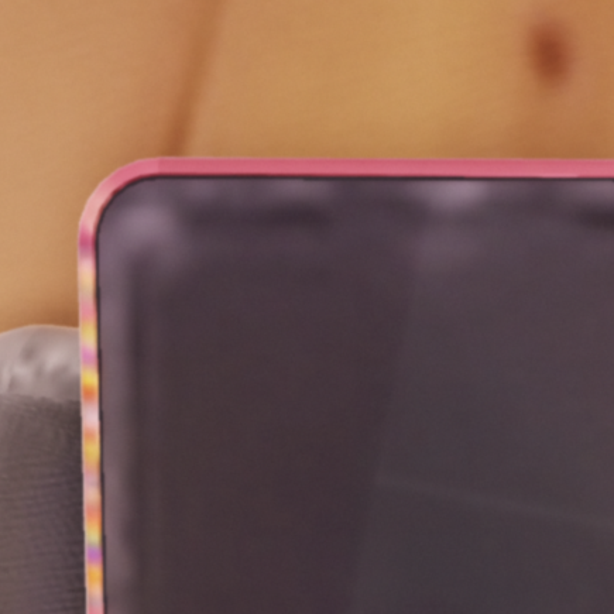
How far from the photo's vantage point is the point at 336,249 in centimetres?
8.4

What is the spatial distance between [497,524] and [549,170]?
0.037 m

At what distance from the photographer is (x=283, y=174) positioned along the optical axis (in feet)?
0.282

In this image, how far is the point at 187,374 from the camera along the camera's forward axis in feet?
0.279

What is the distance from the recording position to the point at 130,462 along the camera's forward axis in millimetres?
85

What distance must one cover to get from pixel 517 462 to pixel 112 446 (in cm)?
4.3

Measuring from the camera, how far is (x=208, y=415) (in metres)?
0.084

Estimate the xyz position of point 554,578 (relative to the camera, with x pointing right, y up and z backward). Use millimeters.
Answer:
(26, -29, -77)

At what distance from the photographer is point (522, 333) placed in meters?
0.081

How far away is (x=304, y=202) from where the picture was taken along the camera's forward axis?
85mm

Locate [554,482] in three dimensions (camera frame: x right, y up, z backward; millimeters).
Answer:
(26, -18, -79)

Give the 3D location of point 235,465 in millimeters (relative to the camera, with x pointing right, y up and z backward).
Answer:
(-8, -17, -83)

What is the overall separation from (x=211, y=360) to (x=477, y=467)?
3.1 centimetres

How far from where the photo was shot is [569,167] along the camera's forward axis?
8.2 centimetres

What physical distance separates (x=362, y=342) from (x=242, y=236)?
1.7cm

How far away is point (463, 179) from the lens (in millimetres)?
84
